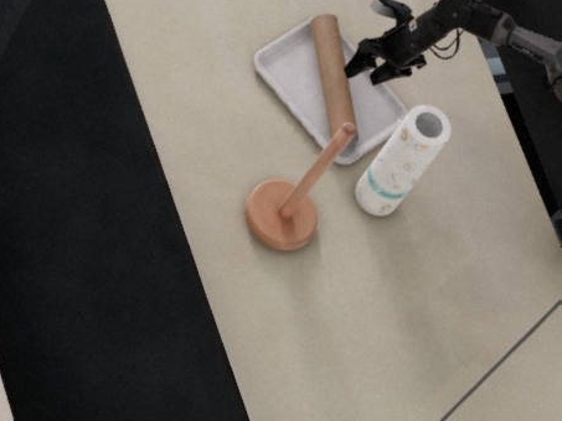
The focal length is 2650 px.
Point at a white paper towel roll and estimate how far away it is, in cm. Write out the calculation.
Position in the image: (413, 138)
Edges: (383, 146), (421, 174)
Apparent size = sqrt((421 - 383)^2 + (174 - 146)^2) = 47 px
Actual size: about 8.2 cm
Depth = focal length * actual size / apparent size = 2650 * 8.2 / 47 = 462.3 cm
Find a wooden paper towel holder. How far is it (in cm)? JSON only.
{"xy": [276, 222], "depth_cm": 454.4}
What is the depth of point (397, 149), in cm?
449.1
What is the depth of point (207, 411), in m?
5.22
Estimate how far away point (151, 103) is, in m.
4.61
